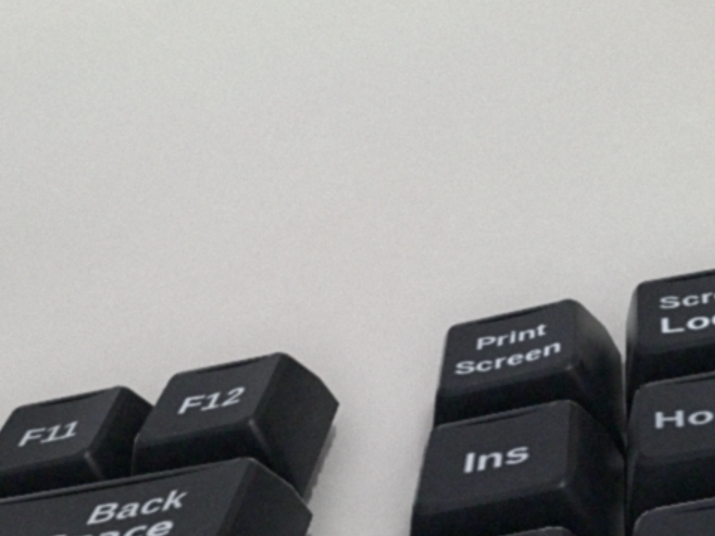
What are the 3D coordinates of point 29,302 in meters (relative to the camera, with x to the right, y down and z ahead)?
(-0.047, 0.005, 0.229)

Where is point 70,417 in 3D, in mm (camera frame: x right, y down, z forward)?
(-30, 15, 164)

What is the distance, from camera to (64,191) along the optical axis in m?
0.269

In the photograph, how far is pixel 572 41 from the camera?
0.257 meters

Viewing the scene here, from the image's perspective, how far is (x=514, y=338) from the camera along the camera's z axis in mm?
149

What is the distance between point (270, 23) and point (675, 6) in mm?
100

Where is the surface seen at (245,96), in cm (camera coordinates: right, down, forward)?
(-2.0, -3.1, 28.6)

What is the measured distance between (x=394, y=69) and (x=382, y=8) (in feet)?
0.136

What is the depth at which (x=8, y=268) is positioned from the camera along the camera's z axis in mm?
245

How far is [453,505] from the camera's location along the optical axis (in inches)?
4.98

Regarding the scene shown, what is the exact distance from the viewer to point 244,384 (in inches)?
6.21

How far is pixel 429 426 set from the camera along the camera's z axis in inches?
6.38

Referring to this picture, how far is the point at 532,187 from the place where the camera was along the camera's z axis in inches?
8.22

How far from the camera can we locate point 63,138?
11.76 inches
